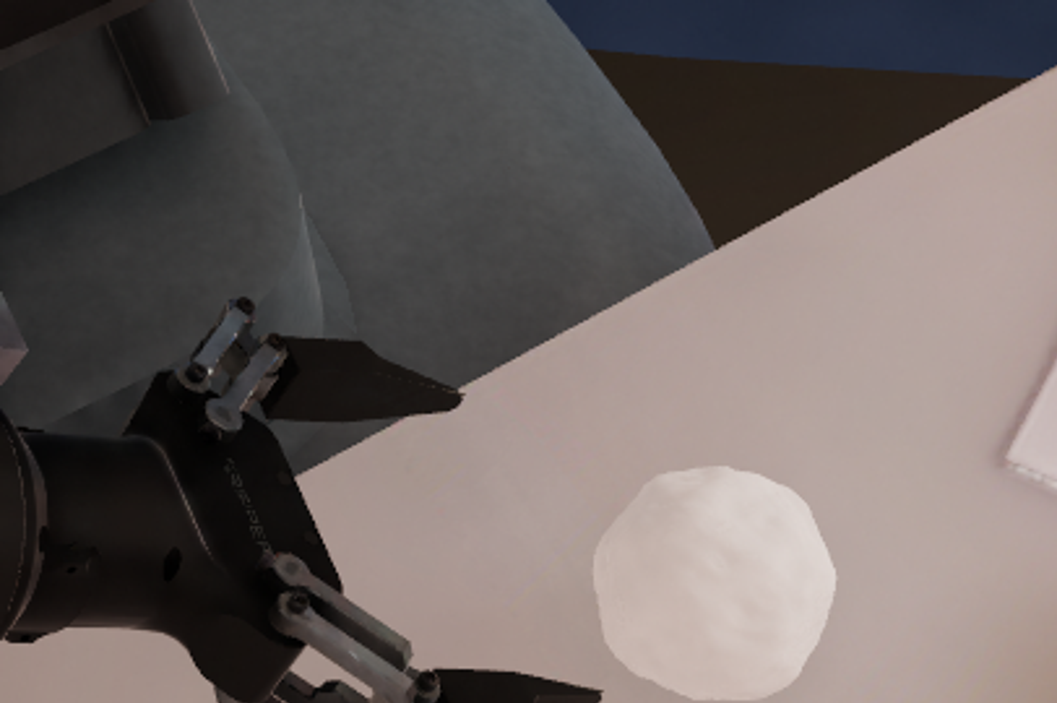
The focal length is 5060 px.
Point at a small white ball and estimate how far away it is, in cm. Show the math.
Location: (722, 576)
Edges: (593, 583), (835, 583)
Size in the image = 835 − 593 = 242 px
Actual size ≈ 6.9 cm
Depth = focal length × actual size / size in the image = 5060 × 6.9 / 242 = 144.3 cm
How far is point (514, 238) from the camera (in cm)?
177.8
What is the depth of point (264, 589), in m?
1.289
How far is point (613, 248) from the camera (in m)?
1.786
